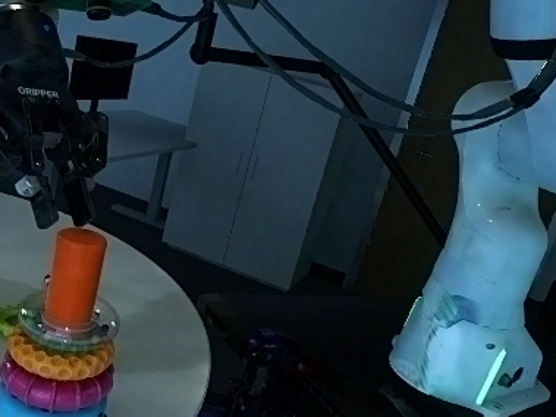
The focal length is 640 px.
depth check: the blue ring at (9, 411) vs the point at (550, 381), which is farther
the point at (550, 381)

depth check: the orange ring at (38, 360) vs the point at (15, 260), which is farther
the point at (15, 260)

depth check: the point at (492, 378) vs the clear ring at (68, 339), which is farther
the point at (492, 378)

depth check: the magenta ring at (74, 392) vs the point at (38, 254), which is farther
the point at (38, 254)

Straight-line distance, the point at (550, 381) to the orange ring at (38, 360)?
926 millimetres

